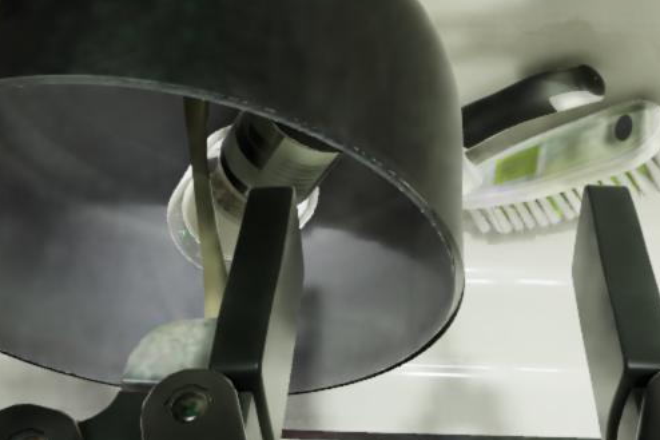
Along the approach direction, how far must the gripper still advance to reach the steel spoon near column 202, row 173? Tell me briefly.
Still 9.9 centimeters.

How far ahead along the tool axis is the white scrub brush near column 524, row 177 from the TCP? Tell me briefly.
Estimated 19.1 centimeters.

gap between jaw tips and the spot at column 652, row 11? Tell me briefly.
22.8 centimeters from the fingertips.

I'm aiming for the steel spoon near column 202, row 173: left or right from here? Answer in a sentence.
I'd say left.

For alignment with the white scrub brush near column 524, row 177, is a rightward move of the end effector required?
yes

